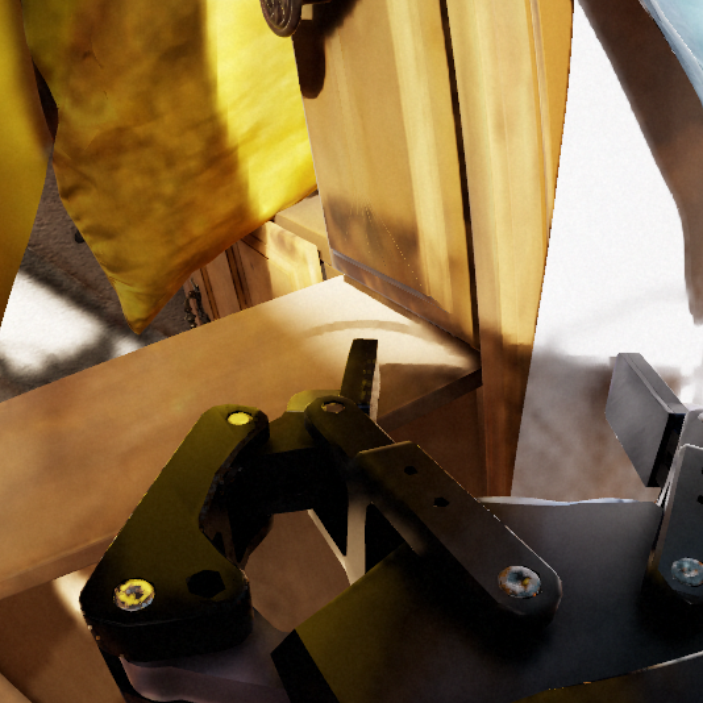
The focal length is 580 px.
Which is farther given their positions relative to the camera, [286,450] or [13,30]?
[13,30]

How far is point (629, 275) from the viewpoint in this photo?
0.15 m

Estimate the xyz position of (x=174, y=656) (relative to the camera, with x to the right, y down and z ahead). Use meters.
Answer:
(-0.024, 0.041, 0.068)

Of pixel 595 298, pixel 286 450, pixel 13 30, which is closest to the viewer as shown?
pixel 286 450

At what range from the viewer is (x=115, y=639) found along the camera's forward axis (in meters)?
0.07

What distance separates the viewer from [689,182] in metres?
0.16

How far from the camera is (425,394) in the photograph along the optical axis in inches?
8.44

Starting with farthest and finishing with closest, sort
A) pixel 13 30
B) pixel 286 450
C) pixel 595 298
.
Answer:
pixel 13 30 > pixel 595 298 > pixel 286 450

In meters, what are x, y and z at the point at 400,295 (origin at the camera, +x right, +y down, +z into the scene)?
(0.020, -0.023, 0.233)

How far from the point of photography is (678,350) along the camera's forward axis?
0.19m

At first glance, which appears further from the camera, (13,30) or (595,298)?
(13,30)

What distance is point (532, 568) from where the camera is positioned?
0.07 m

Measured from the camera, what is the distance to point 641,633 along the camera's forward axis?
0.06 m

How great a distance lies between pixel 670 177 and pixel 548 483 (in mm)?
102

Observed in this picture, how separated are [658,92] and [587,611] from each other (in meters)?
0.14

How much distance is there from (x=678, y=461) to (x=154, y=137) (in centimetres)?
32.4

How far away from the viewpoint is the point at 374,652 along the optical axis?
0.07 m

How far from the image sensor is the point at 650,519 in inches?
3.41

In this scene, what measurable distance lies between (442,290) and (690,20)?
0.393ft

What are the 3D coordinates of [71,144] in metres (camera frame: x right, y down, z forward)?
(-0.177, -0.127, 0.317)

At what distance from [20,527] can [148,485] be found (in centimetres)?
5.1

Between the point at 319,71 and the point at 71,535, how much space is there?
0.626 ft
